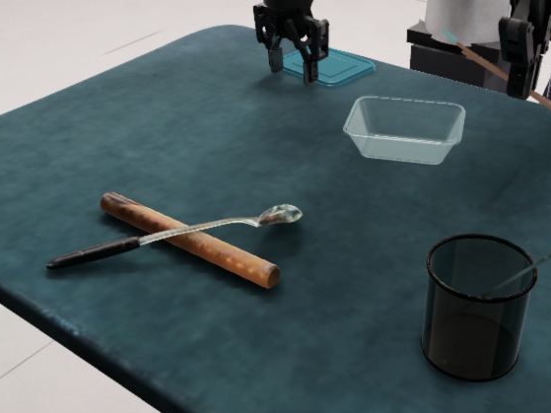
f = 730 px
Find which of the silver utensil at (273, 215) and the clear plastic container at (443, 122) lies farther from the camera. The clear plastic container sits farther back.
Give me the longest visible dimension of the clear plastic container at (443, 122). 14.4 centimetres end to end.
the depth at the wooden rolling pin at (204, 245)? Approximately 75.4 centimetres.
